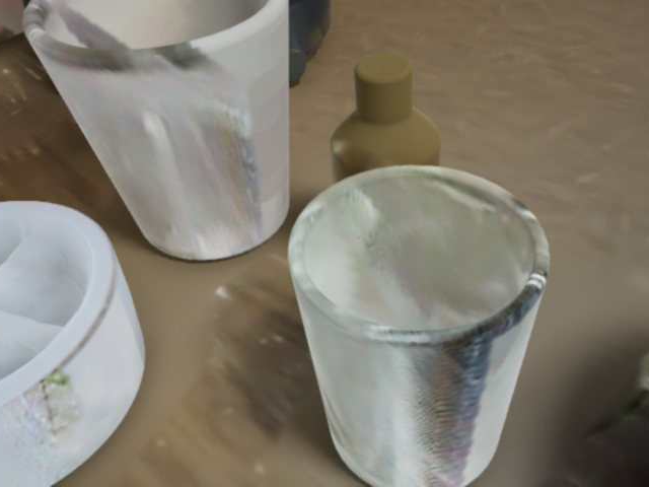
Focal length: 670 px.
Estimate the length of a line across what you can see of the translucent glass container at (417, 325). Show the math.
True span ≈ 4.8 cm
Opposite edges: (303, 325), (533, 325)
Span in pixels = 533 - 303 = 230 px
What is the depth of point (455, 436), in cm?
15.2
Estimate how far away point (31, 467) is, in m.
0.179
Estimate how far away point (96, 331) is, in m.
0.181
